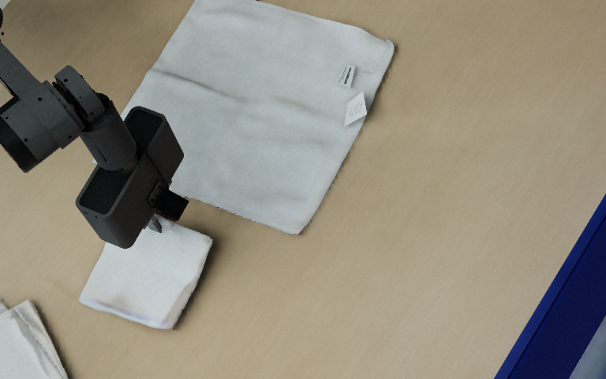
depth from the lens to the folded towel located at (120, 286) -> 4.6 feet.
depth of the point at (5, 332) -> 4.5 feet.
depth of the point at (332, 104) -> 4.9 feet.
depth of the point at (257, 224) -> 4.7 feet.
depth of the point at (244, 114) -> 4.9 feet.
